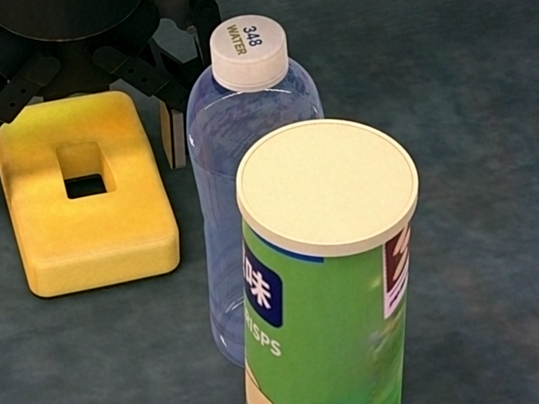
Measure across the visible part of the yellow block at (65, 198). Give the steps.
Actual size ≈ 7.4 cm
Edges: (9, 213), (159, 174)
Apparent size = √((159 − 9)² + (213 − 174)²) = 155 px
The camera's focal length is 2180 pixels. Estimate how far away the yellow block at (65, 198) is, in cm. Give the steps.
Distance = focal length × actual size / apparent size = 2180 × 7.4 / 155 = 104.1 cm
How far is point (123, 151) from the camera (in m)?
1.062
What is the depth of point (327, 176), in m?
0.829
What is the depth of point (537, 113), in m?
1.115
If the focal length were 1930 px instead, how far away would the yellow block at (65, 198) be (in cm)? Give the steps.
Distance = focal length × actual size / apparent size = 1930 × 7.4 / 155 = 92.1 cm
